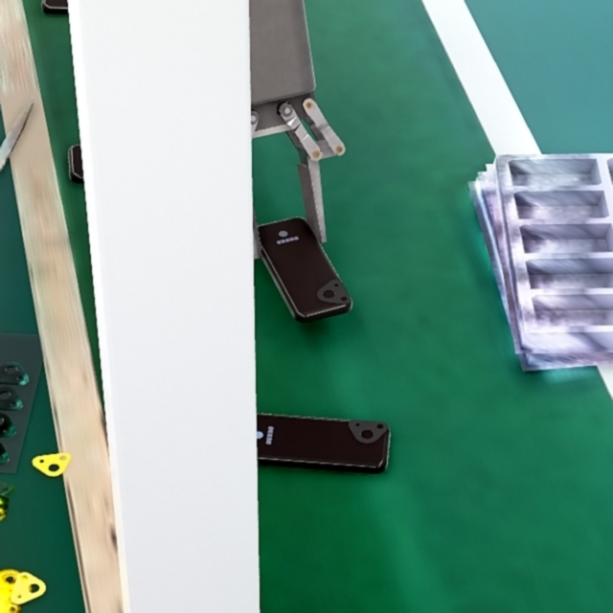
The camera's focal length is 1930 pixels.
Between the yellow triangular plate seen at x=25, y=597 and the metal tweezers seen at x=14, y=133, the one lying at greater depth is the metal tweezers.
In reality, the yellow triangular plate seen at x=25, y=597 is 0.02 m wide.
